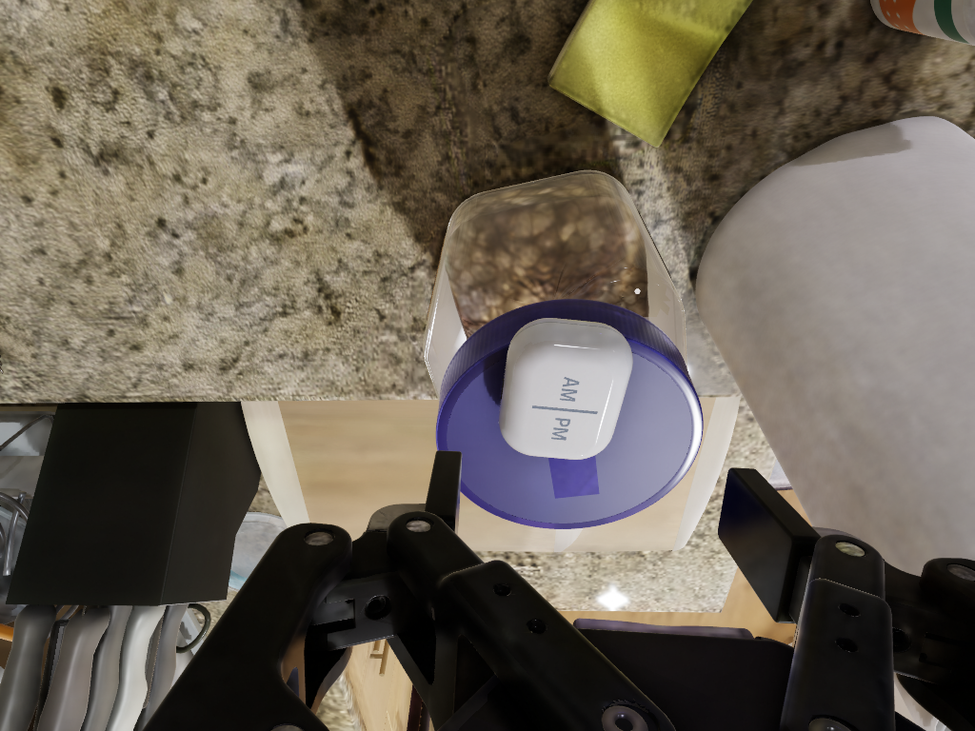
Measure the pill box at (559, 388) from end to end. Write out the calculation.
Physical size: about 4.4 cm
Opposite edges: (502, 380), (623, 397)
Size in pixels = sqrt((623 - 502)^2 + (397 - 380)^2) = 122 px
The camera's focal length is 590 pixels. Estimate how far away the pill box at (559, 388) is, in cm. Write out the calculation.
Depth = focal length * physical size / size in pixels = 590 * 4.4 / 122 = 21.3 cm
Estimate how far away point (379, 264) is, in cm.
39.6
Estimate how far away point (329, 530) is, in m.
0.113
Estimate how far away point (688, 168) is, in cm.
35.4
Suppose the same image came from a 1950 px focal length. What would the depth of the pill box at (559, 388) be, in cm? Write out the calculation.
Depth = focal length * physical size / size in pixels = 1950 * 4.4 / 122 = 70.3 cm
